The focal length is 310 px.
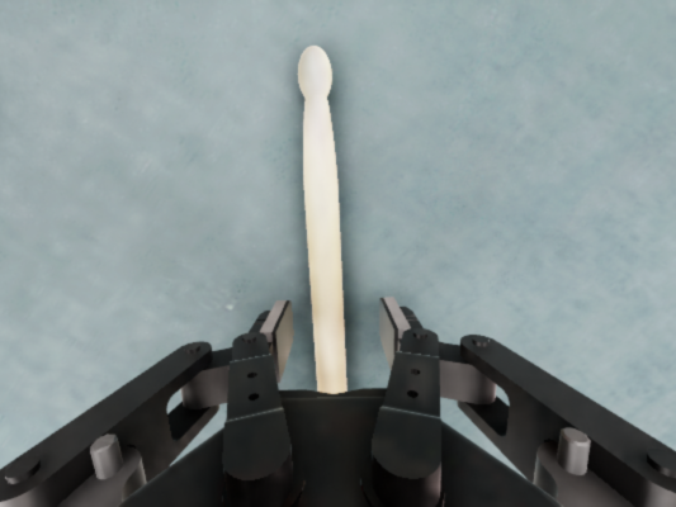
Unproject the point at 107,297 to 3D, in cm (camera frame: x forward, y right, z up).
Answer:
(16.6, -12.8, -2.4)

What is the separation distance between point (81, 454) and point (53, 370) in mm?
161

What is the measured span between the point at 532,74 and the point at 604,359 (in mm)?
155

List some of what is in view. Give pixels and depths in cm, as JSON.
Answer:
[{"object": "wooden drumstick", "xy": [327, 274], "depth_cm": 14.7}]

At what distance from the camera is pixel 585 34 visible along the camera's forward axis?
0.462 feet

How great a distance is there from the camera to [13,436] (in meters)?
0.185

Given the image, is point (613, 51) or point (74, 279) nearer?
point (613, 51)

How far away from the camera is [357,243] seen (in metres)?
0.160

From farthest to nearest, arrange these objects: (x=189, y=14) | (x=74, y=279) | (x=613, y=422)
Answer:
(x=74, y=279) → (x=189, y=14) → (x=613, y=422)

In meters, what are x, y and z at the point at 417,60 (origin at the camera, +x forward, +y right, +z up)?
(0.142, 0.036, 0.088)

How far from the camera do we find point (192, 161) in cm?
15.1

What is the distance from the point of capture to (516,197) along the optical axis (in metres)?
0.156

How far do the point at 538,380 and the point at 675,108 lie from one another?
15.7 cm

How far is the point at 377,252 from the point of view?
162 millimetres

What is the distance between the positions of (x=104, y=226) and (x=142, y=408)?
120 millimetres

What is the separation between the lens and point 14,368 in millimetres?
175

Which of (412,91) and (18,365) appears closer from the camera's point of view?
(412,91)

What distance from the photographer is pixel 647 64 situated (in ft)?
0.472
